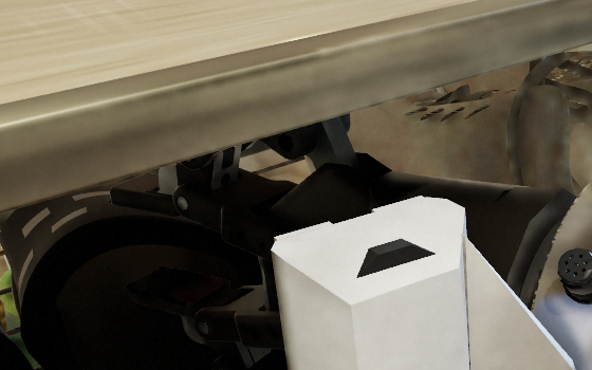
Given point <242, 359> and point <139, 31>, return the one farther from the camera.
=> point <242, 359>
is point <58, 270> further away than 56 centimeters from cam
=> no
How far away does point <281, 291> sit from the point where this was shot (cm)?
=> 17
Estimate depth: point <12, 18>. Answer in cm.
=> 20
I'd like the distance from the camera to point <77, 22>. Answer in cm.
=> 20
